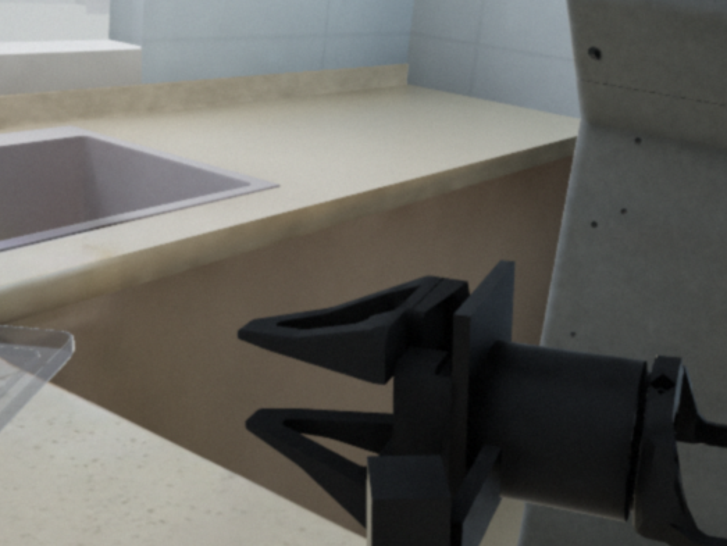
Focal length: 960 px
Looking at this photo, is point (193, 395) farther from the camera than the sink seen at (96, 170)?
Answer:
No
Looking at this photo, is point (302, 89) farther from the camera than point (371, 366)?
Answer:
Yes
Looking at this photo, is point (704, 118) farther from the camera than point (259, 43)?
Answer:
No
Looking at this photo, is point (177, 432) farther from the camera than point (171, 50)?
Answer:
No
